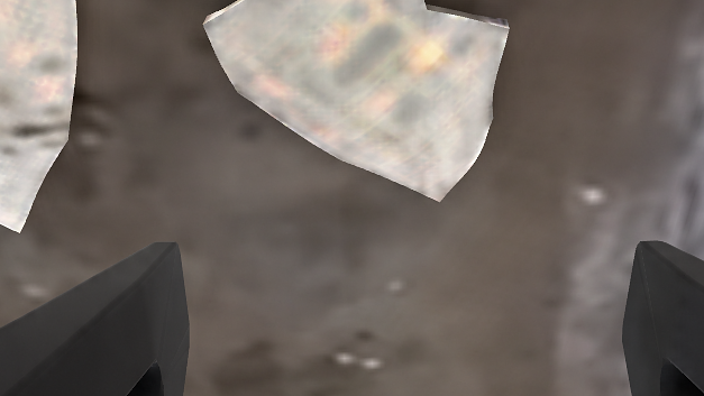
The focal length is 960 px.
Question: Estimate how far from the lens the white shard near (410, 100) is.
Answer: Approx. 5.0 inches

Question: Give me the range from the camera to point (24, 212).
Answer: Approx. 5.6 inches

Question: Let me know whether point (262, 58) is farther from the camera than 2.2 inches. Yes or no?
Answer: Yes

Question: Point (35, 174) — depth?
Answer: Approx. 5.4 inches

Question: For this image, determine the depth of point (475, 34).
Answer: Approx. 4.8 inches

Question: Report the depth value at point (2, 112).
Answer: Approx. 5.0 inches

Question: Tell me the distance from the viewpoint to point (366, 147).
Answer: Approx. 5.3 inches

